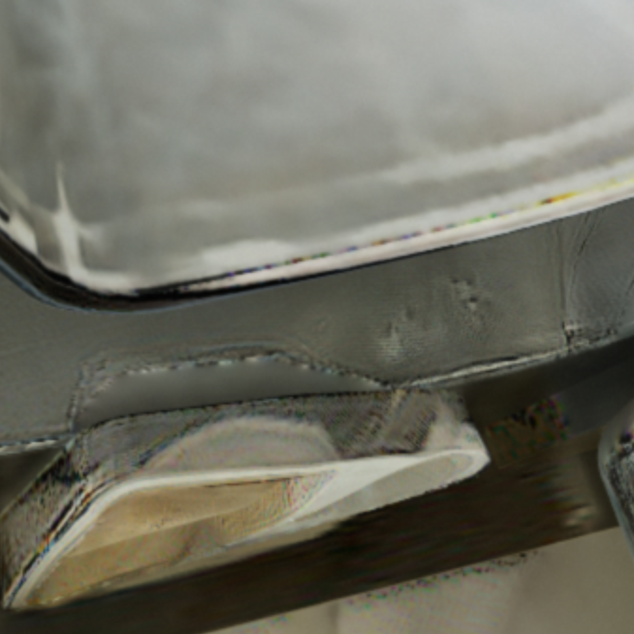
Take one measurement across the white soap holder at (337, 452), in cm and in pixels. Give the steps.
True span ≈ 17.1 cm
Edges: (0, 533), (464, 400)
Span in pixels = √((464 - 0)² + (533 - 400)²) = 483 px
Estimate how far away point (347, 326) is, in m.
0.361
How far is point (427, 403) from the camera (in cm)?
35.9
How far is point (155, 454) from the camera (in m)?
0.288
